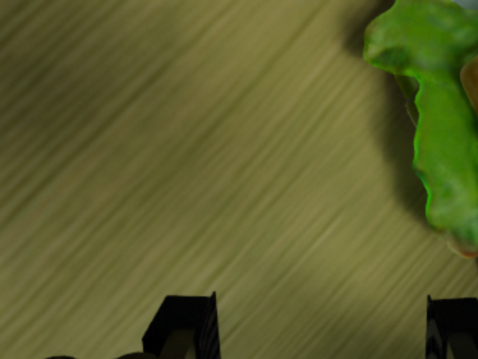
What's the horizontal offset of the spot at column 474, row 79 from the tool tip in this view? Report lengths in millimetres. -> right: 52 millimetres
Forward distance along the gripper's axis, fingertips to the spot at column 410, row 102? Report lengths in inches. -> ~6.2 inches
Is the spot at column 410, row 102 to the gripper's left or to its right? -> right
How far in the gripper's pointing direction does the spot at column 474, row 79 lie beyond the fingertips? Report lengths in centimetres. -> ~13.3 centimetres
